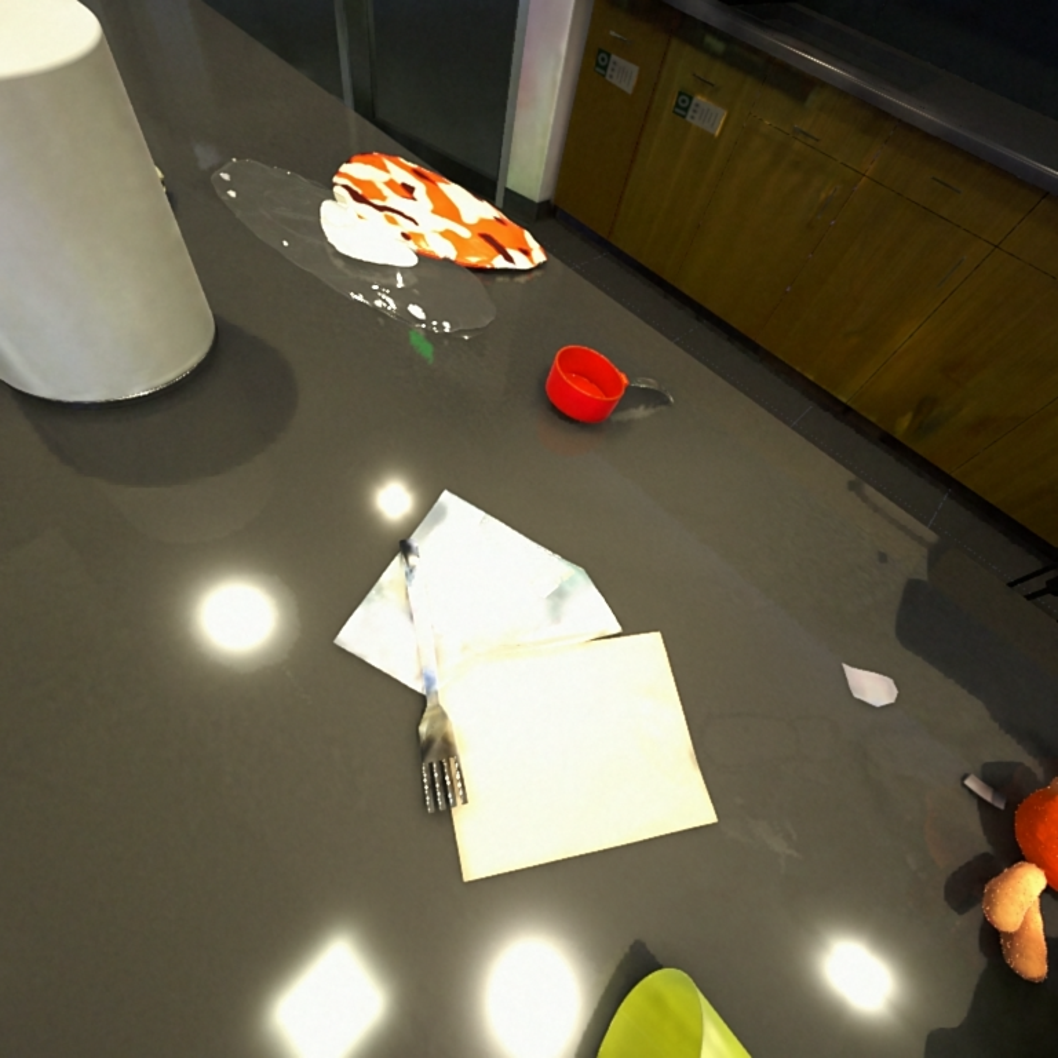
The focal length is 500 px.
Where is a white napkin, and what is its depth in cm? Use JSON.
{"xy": [482, 577], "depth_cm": 39.1}
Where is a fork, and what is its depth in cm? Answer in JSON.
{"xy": [434, 736], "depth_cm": 32.2}
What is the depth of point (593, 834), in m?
0.314
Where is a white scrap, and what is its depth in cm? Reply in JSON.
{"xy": [876, 692], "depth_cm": 40.2}
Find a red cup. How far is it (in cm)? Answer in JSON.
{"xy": [597, 385], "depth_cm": 53.3}
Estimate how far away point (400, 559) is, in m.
0.388
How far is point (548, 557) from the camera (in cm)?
41.4
